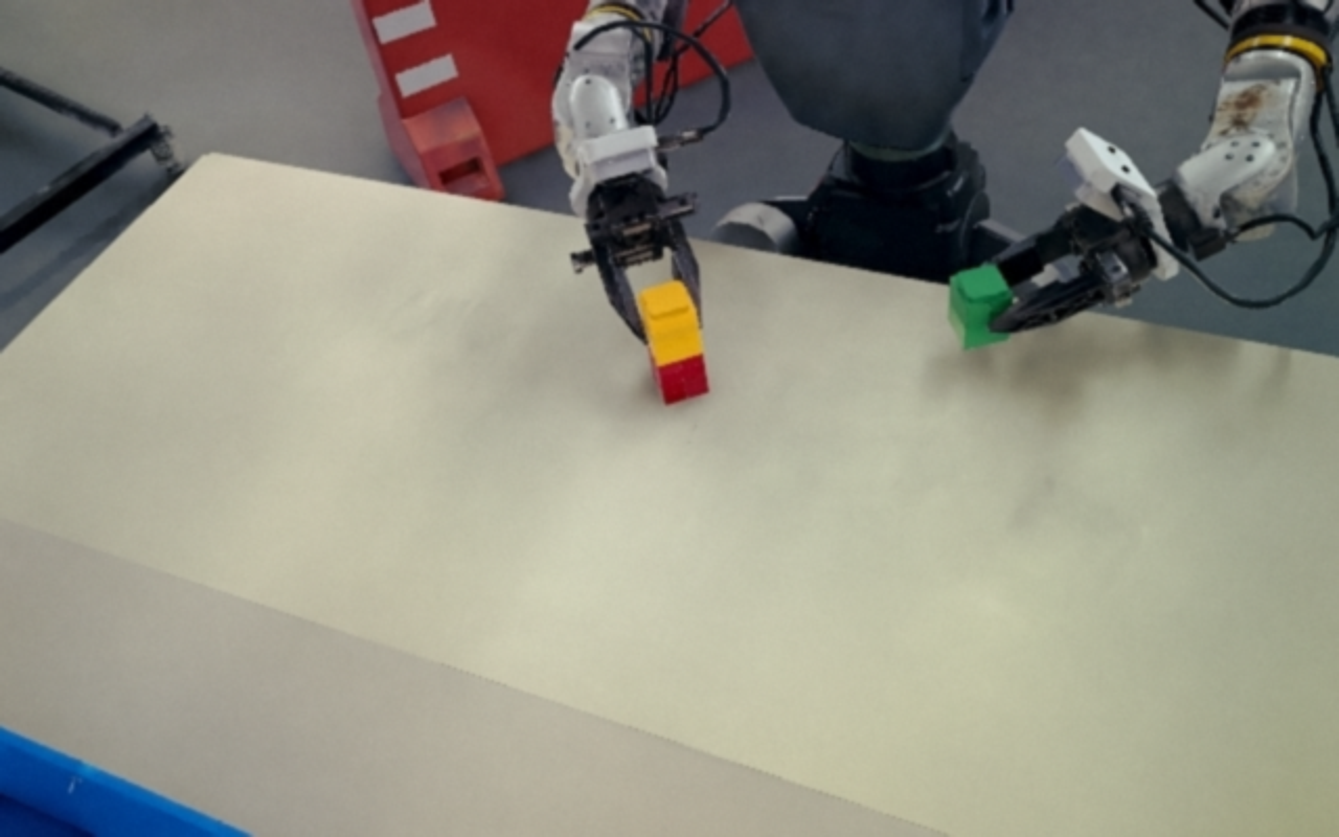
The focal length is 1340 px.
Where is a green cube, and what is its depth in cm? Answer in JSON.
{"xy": [980, 291], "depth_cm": 85.8}
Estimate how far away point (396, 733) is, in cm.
77.0
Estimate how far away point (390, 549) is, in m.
0.865
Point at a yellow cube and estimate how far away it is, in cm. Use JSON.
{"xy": [674, 306], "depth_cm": 86.3}
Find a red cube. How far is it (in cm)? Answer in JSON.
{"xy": [681, 383], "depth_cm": 90.7}
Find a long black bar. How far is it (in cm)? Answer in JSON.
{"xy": [19, 216], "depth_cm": 232.4}
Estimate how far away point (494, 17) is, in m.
2.252
